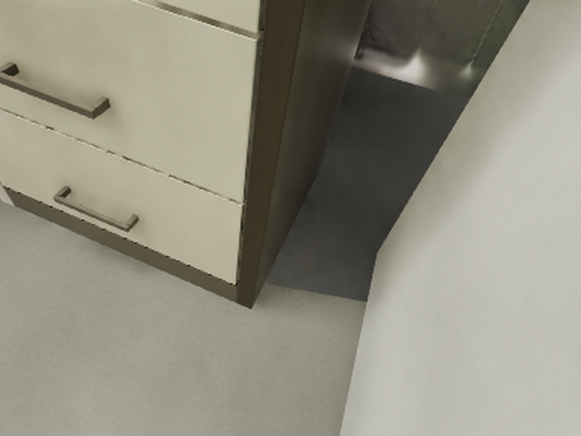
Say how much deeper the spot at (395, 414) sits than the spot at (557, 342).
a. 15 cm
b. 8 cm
a.
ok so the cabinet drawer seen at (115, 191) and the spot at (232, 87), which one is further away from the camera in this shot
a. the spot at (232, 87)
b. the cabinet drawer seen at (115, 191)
b.
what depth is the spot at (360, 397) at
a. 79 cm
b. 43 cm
b.
